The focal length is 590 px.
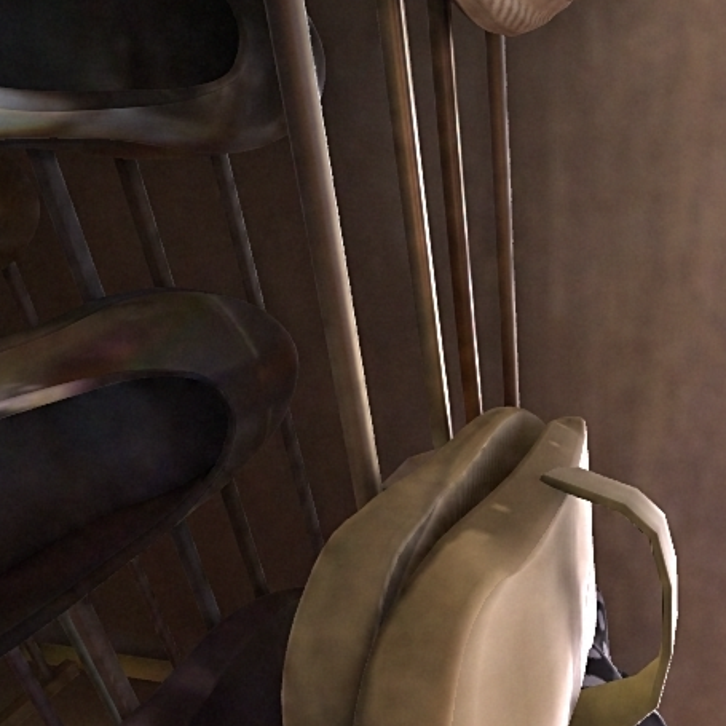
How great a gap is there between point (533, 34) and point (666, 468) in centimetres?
24.8

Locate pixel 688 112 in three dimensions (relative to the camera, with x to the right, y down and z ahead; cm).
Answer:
(16.6, -12.2, 28.5)

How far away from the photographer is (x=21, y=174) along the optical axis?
0.425 m

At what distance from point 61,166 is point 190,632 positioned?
395mm

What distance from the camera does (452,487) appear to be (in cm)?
15.9

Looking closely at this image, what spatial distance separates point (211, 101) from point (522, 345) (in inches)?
7.89

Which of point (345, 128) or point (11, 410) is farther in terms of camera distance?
point (345, 128)

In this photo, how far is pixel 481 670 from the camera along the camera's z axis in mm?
96

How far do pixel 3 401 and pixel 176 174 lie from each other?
27.2 cm

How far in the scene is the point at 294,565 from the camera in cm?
50.3

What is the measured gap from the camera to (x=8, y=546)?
0.239m

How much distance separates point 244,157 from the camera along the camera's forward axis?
0.411 metres

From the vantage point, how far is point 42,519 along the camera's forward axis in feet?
0.821

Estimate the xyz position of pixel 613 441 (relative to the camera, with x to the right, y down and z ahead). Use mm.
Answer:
(163, 51, 345)

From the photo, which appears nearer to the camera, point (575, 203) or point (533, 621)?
point (533, 621)

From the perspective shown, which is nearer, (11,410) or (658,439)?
(11,410)

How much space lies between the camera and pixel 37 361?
221mm
